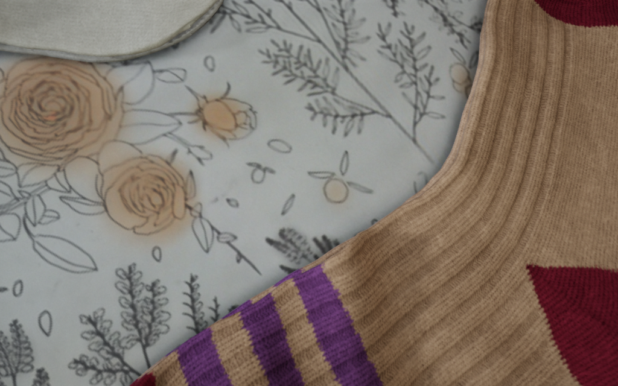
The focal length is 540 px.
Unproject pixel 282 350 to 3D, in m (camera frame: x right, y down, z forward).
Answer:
(-0.008, 0.047, 0.160)

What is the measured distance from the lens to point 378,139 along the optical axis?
0.21 m

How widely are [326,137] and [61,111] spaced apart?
91 mm

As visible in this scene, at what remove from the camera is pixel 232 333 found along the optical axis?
6.32 inches

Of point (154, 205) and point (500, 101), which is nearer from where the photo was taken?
point (154, 205)

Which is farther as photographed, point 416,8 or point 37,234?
point 416,8

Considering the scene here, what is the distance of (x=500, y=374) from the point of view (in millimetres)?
178

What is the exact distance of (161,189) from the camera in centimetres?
18.0

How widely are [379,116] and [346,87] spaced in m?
0.02

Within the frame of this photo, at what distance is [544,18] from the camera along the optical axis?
233 mm

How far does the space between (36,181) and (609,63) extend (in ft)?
0.75

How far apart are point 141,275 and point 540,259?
5.48 inches

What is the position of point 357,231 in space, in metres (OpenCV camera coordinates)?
(0.017, 0.014, 0.193)

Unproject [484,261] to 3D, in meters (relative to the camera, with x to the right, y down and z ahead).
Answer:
(0.062, 0.024, 0.192)

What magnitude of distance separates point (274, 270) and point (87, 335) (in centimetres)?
6.0

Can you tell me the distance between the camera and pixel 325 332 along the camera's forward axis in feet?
0.54

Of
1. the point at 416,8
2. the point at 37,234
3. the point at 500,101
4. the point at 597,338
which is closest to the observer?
the point at 37,234

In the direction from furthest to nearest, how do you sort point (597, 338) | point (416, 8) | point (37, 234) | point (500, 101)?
point (416, 8)
point (500, 101)
point (597, 338)
point (37, 234)

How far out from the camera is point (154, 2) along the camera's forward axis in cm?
19.0

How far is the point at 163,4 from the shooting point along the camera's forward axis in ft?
0.63

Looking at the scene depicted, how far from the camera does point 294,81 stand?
20.5 centimetres

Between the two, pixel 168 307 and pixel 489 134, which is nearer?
pixel 168 307

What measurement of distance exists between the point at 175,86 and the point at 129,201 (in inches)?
1.75
